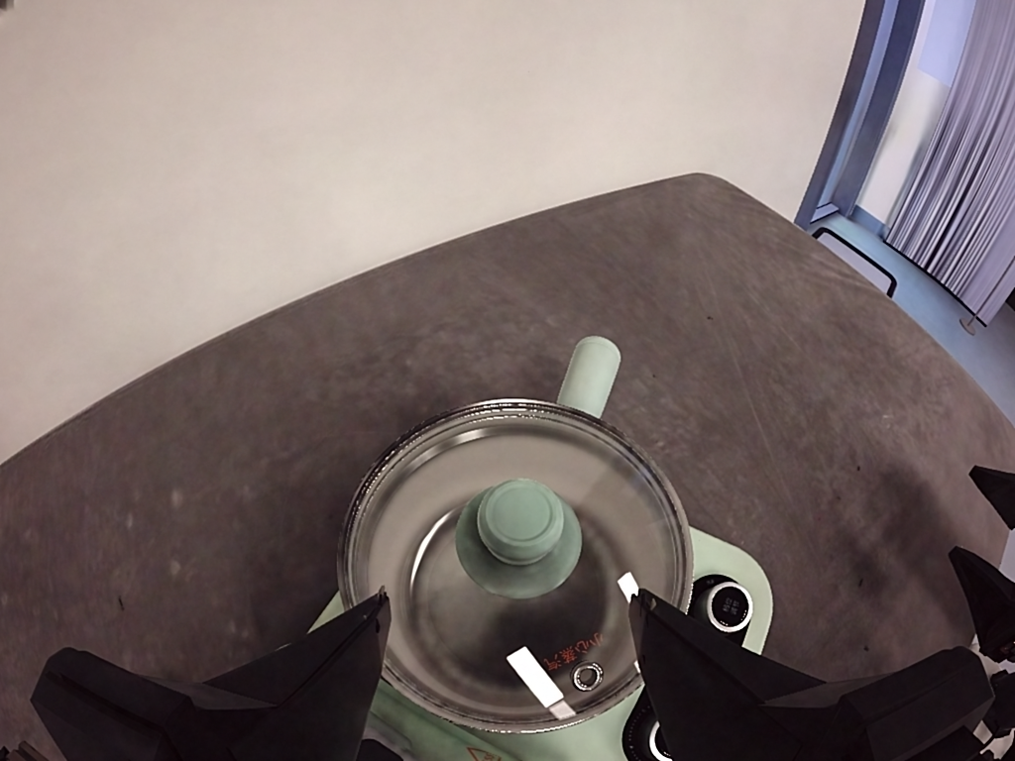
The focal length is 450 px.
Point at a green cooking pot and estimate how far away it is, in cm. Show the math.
Pixel: (597, 380)
Opposite edges: (569, 366), (613, 382)
Span in the image = √((613 − 569)² + (382 − 366)²) = 47 px
Actual span ≈ 3.0 cm
Depth = focal length × actual span ÷ span in the image = 450 × 3.0 ÷ 47 = 28.7 cm
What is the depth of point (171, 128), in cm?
28.8
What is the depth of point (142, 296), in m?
0.373
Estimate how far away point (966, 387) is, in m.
0.431
